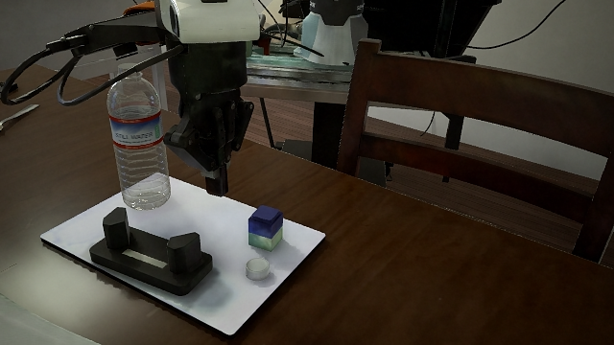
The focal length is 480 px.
**Is it the chair at (590,109) or the white board at (184,264) that's farther from the camera?
Options: the white board | the chair**
the chair

**How far off is the water bottle at (137,127) from whoever took this picture?
Options: 0.280m | 0.586m | 0.134m**
0.586m

**closer one? the spot at pixel (83,247) / the spot at pixel (62,189)
Options: the spot at pixel (83,247) | the spot at pixel (62,189)**
the spot at pixel (83,247)

**Is the spot at pixel (64,243) located more distant from the camera compared to the spot at pixel (25,168)?
Options: Yes | No**
No

**The spot at pixel (179,195) or the spot at pixel (234,241): which one is farther away from the camera?
Options: the spot at pixel (234,241) | the spot at pixel (179,195)**
the spot at pixel (179,195)

**What is the Euclidean distance between the white board at (184,264) and the chair at (590,109)?
Options: 0.550m | 0.268m**
0.550m

**Depth estimate for the spot at pixel (221,204), please.
Options: 0.669m | 0.996m**
0.669m

